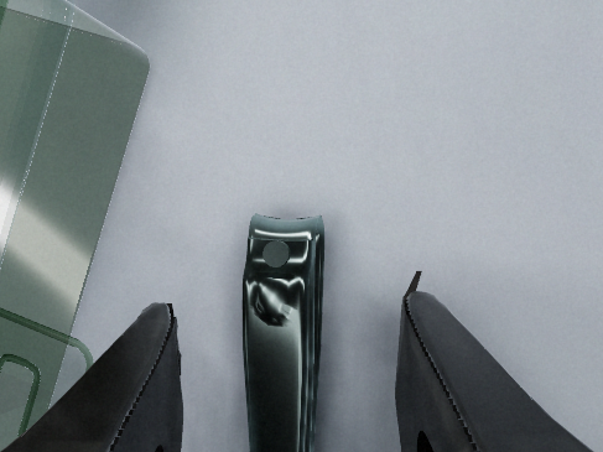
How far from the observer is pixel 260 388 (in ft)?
0.351

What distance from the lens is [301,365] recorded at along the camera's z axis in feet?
0.345

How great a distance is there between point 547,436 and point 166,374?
0.044 m

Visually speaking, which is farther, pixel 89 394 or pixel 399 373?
pixel 399 373

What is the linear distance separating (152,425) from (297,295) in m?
0.033

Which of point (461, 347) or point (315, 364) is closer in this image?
point (461, 347)

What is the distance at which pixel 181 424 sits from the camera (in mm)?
97

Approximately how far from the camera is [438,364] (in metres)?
0.075

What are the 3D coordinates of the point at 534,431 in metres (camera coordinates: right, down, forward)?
(0.021, 0.018, 0.062)

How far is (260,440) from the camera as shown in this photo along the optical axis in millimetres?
108

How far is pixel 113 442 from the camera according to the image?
0.208 ft

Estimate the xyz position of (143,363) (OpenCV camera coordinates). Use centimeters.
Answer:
(-1.7, 1.5, 7.8)

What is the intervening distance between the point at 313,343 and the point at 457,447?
0.145 ft

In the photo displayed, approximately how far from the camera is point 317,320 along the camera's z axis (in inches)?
4.48

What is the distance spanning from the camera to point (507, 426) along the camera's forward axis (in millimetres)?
63
